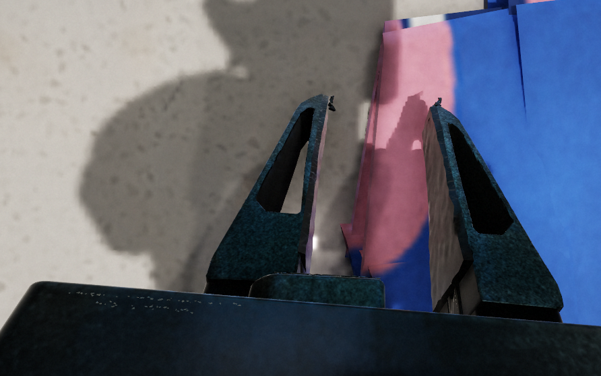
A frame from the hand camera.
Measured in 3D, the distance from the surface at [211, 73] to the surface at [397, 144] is 0.074 meters.
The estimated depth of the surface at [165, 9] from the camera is 0.143 meters.
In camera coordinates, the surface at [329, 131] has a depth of 0.147 meters.
